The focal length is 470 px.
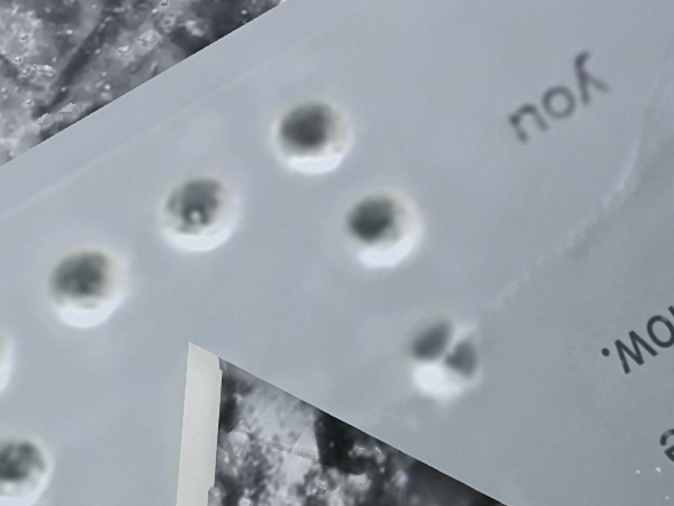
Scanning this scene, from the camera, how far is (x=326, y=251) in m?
0.090

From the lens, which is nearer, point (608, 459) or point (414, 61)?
point (608, 459)

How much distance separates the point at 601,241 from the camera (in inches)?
3.19

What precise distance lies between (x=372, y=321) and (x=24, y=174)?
73mm

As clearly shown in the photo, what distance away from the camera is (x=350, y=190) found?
0.092 metres

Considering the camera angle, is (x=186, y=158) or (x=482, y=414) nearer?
(x=482, y=414)

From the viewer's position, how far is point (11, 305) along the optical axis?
0.099m

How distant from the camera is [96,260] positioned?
98mm

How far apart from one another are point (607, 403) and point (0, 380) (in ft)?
0.366

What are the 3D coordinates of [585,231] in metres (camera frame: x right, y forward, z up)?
(0.047, 0.082, 0.004)

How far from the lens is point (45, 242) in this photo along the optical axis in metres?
0.101

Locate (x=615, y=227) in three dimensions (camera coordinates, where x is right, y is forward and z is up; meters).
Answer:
(0.053, 0.081, 0.005)

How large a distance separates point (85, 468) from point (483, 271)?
0.267 feet

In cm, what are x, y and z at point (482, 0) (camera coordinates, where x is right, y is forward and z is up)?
(3.0, 9.7, 4.9)

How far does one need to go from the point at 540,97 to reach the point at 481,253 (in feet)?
0.108

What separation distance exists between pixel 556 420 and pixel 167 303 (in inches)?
2.97

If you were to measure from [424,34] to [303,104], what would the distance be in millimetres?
27

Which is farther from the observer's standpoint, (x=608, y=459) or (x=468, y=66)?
(x=468, y=66)

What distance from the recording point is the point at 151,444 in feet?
0.288

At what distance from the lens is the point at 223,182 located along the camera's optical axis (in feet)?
0.320

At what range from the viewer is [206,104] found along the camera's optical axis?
0.102 meters
